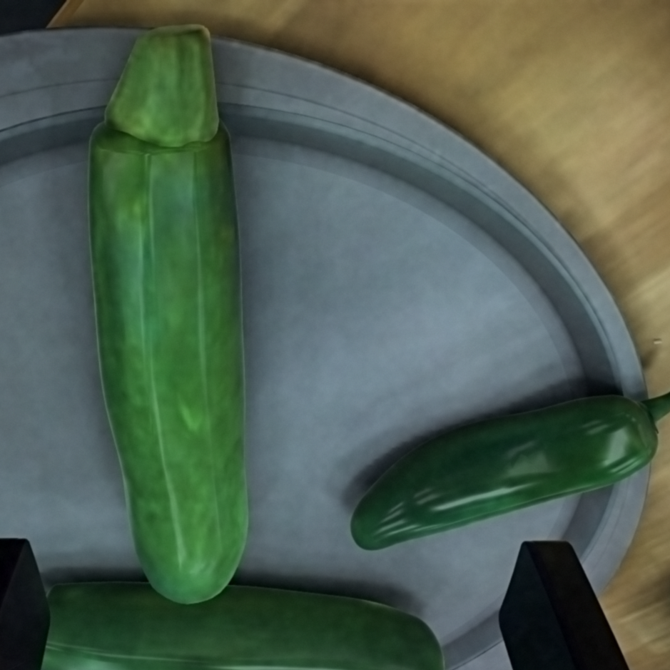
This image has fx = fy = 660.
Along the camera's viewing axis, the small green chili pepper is 9in out.
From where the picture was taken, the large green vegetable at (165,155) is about 6in away.
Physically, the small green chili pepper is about 4in in length.
